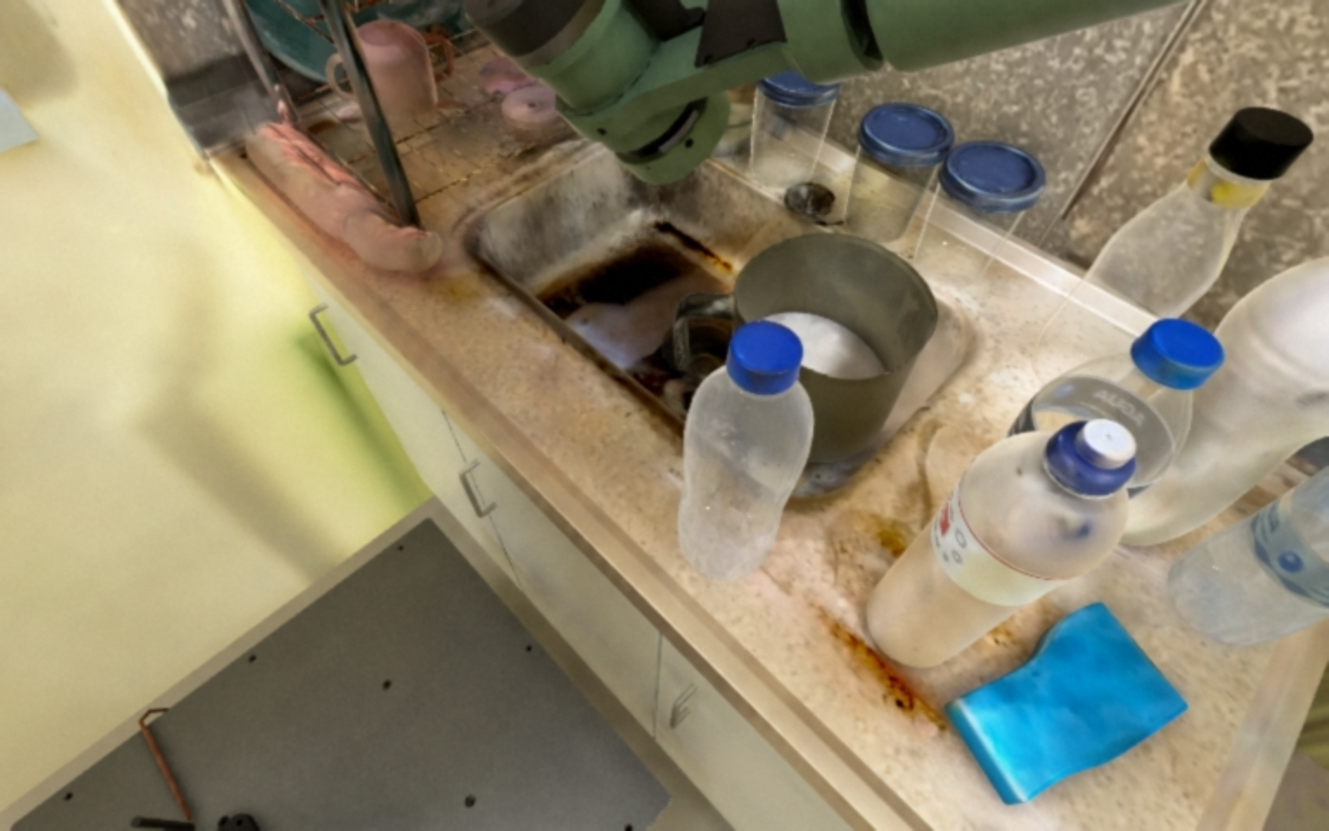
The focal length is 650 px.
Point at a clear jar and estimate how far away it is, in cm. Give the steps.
Position in the image: (784, 151)
Endpoints: (752, 137), (821, 146)
Span in pixels = √((821 − 752)² + (146 − 137)²) = 70 px
Actual span ≈ 7.3 cm
Depth = focal length × actual span / span in pixels = 650 × 7.3 / 70 = 67.8 cm
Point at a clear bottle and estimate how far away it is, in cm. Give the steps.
Position in the image: (1153, 267)
Endpoints: (1114, 233), (1188, 308)
Span in pixels = √((1188 − 1114)² + (308 − 233)²) = 105 px
Actual span ≈ 7.1 cm
Depth = focal length × actual span / span in pixels = 650 × 7.1 / 105 = 44.0 cm
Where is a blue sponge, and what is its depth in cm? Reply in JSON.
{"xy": [1049, 729], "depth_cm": 38.2}
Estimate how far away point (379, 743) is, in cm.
82.3
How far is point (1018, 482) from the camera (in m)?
0.27
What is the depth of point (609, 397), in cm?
54.4
